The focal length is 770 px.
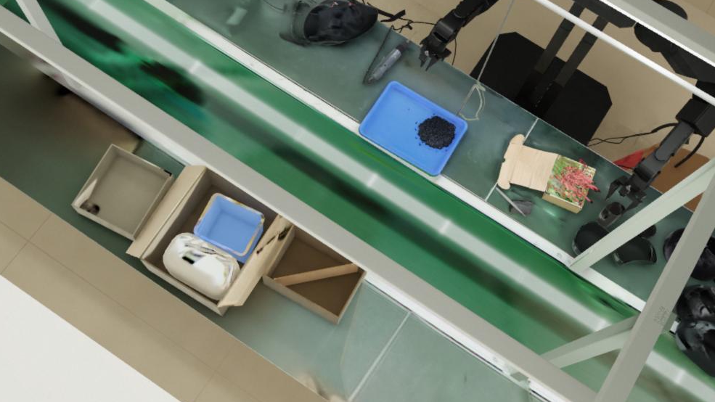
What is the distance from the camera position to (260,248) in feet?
8.138

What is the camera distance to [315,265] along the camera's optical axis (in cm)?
262.6

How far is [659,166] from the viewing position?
8.363 ft

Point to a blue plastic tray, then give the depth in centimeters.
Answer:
[394,124], 281.1 centimeters

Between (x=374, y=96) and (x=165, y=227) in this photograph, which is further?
(x=374, y=96)

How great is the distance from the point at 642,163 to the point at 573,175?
242mm

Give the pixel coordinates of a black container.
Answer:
(605, 218)

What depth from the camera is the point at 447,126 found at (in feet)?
9.214

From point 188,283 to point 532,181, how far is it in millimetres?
1244

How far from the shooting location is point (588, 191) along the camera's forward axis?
278.3cm

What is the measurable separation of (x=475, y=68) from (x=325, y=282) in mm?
1381

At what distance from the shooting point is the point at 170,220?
2500 mm

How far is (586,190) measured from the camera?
8.900 ft

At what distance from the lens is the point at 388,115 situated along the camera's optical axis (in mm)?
2821

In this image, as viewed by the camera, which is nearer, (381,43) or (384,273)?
(384,273)

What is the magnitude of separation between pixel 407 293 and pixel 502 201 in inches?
50.90

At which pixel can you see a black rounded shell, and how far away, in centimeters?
(714,356), 254.1 centimeters

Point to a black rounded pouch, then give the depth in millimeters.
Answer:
(325,27), 2838 millimeters

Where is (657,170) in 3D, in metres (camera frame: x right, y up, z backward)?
(0.993, 0.102, -2.550)

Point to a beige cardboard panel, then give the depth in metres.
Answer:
(538, 162), 2.770 metres

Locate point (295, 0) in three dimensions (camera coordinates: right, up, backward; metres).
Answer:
(-0.239, 0.769, -2.949)

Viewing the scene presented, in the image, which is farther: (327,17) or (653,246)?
(327,17)
